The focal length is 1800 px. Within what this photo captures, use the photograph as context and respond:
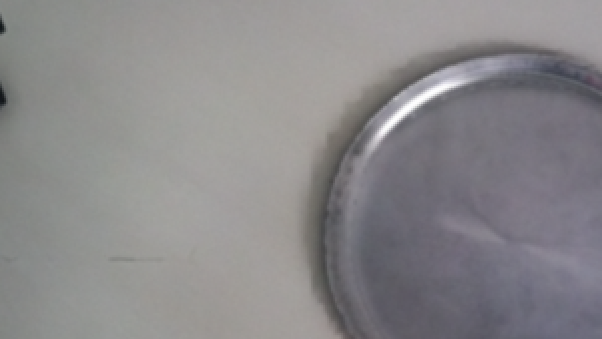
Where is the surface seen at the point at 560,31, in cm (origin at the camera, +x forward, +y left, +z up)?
(126.1, -18.3, 9.7)

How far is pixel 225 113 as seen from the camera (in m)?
1.27

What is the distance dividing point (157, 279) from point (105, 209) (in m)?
0.06

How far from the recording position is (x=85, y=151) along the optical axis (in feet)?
4.18

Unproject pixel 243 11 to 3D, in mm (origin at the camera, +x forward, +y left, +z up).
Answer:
(1293, 41, 113)

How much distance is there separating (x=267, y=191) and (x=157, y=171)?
80 mm

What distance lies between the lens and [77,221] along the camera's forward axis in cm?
126.0

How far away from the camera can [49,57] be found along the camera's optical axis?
1300mm

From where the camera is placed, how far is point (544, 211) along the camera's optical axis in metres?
1.22

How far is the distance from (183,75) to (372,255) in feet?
0.62

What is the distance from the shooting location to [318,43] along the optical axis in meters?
1.28

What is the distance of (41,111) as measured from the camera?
1.29 meters

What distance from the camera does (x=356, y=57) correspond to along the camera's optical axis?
127.3 centimetres

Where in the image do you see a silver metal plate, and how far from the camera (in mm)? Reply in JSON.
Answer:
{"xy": [500, 231], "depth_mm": 1221}

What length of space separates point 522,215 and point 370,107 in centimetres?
13.3
